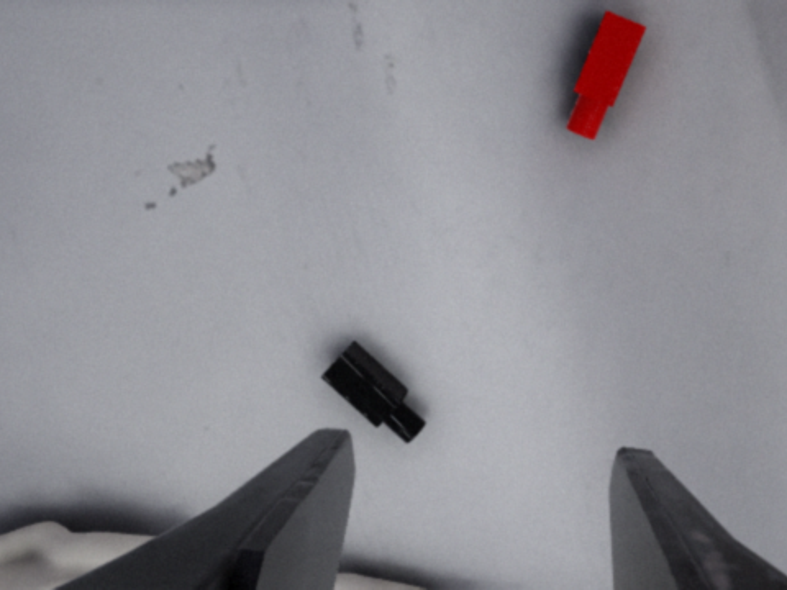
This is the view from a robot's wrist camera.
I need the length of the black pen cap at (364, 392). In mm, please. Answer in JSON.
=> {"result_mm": 33}
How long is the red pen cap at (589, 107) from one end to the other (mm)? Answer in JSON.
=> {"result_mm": 33}
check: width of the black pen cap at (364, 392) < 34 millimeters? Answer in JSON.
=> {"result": true}
